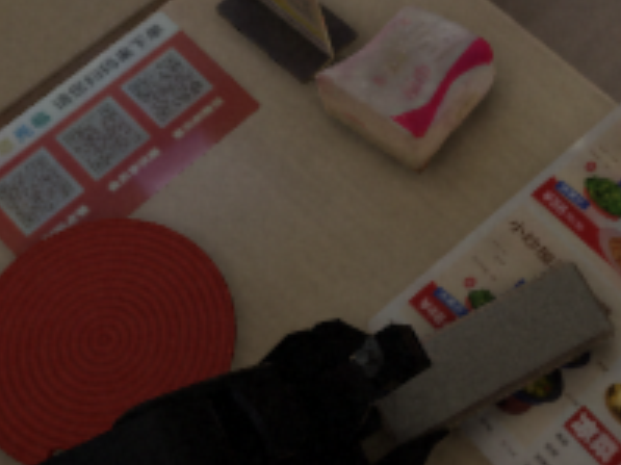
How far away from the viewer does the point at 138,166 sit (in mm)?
670

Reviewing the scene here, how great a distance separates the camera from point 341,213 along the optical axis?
632 mm

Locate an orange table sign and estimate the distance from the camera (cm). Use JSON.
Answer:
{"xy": [279, 26], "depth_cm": 69.0}

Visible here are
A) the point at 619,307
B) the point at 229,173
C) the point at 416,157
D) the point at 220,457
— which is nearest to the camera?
the point at 220,457

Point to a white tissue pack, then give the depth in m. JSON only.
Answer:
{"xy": [429, 98], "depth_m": 0.598}

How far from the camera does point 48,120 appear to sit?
27.40 inches

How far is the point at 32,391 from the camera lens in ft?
2.028

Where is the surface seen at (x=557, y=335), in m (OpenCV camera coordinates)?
(0.161, 0.068, 0.545)

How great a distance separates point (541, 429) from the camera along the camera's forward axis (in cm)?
55.3

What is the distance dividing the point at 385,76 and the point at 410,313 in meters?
0.166

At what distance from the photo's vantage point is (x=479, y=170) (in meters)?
0.627

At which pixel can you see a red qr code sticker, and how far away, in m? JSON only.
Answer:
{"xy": [79, 154], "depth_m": 0.681}

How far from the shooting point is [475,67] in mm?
610

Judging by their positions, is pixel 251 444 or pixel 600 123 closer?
pixel 251 444

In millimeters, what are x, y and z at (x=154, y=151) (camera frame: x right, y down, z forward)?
(-111, -60, 673)

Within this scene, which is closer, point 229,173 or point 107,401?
point 107,401

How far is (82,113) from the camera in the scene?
0.693m

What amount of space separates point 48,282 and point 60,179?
0.262 feet

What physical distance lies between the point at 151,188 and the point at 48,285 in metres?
0.096

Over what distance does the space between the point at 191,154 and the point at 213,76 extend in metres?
0.067
